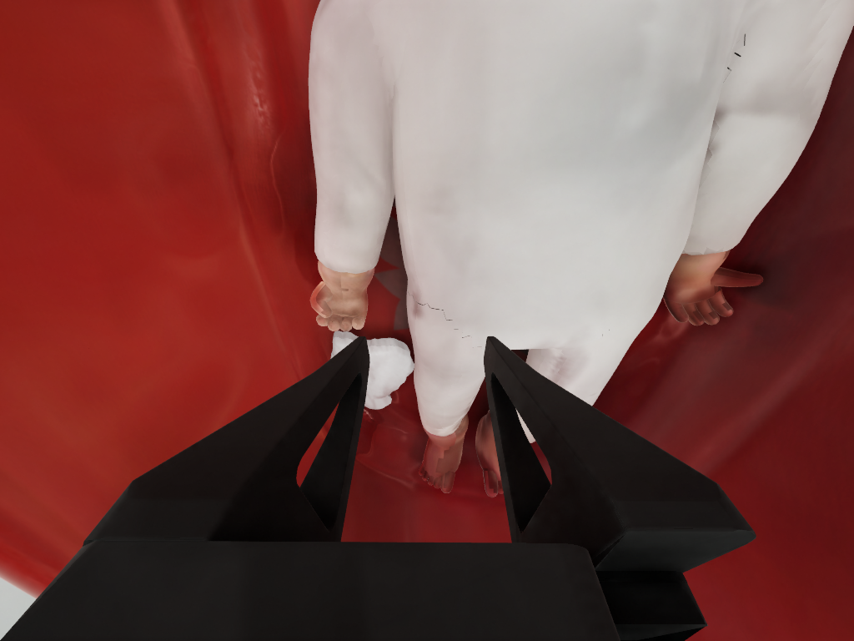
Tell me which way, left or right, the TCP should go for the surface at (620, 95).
right

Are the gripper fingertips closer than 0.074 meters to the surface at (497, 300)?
Yep

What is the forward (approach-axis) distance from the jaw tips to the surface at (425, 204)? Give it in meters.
0.047

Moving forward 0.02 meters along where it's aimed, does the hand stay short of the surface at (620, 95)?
Yep

